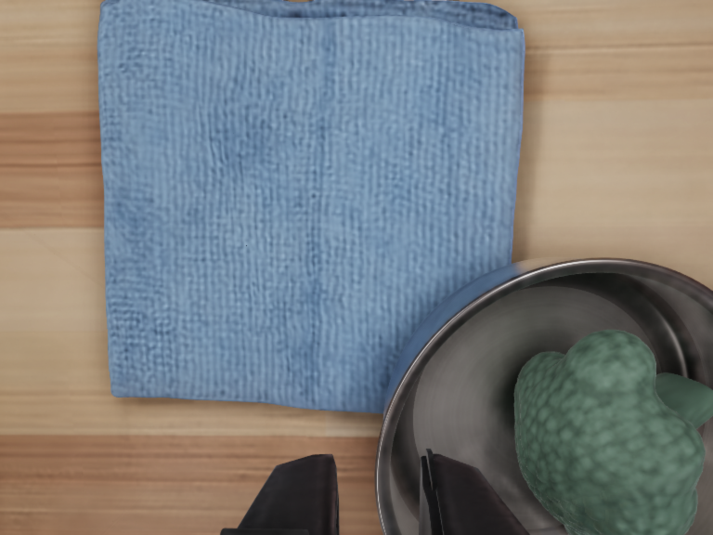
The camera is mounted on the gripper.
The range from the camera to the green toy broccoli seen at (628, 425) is 6.2 in.
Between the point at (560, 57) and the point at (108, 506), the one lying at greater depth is the point at (108, 506).
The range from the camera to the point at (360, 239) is 7.5 in.
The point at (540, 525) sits 8.2 in from the camera.
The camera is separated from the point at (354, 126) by 7.3 in.
